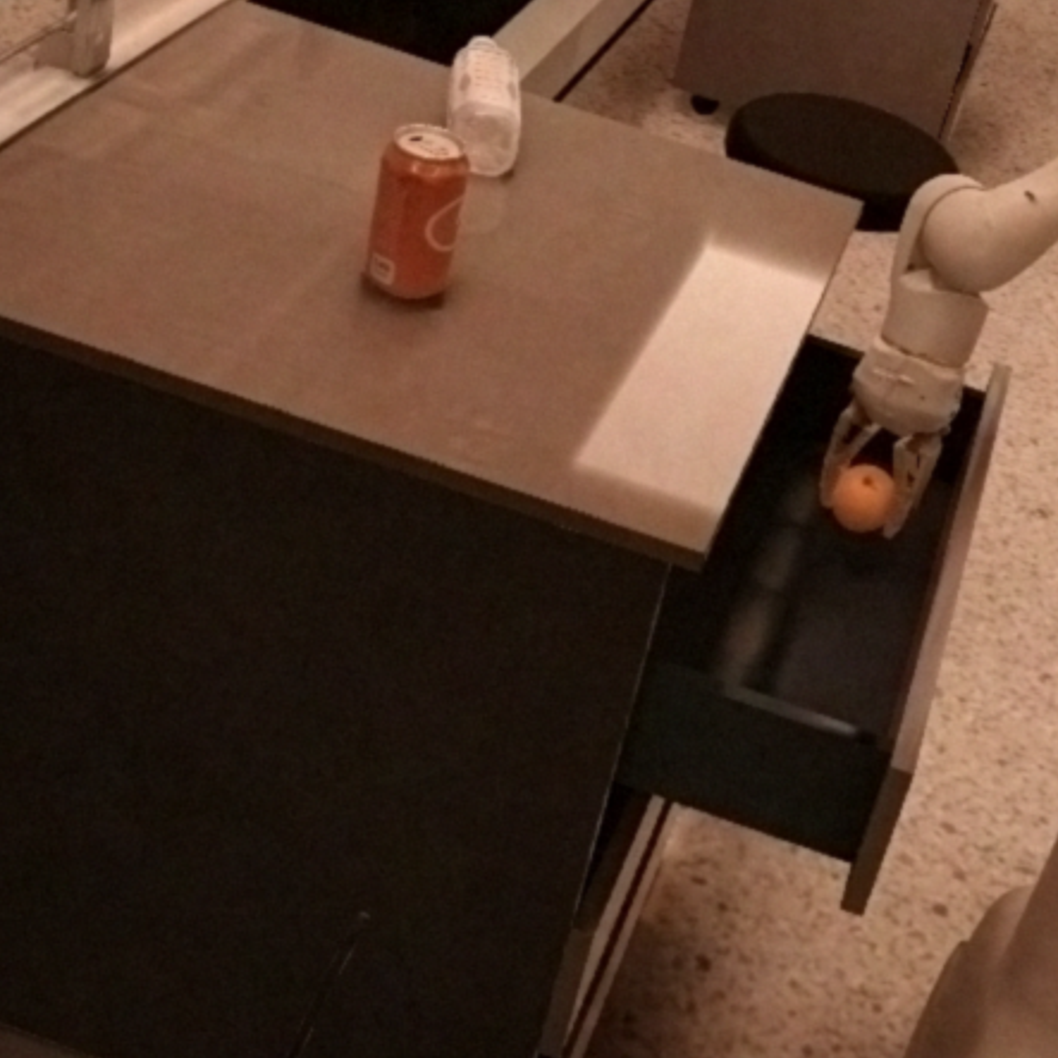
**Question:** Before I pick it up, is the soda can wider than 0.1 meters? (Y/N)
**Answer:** N

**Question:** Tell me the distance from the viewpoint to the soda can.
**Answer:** 1.51 meters

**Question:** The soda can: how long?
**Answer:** 0.13 meters

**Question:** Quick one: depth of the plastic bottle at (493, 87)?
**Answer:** 1.76 meters

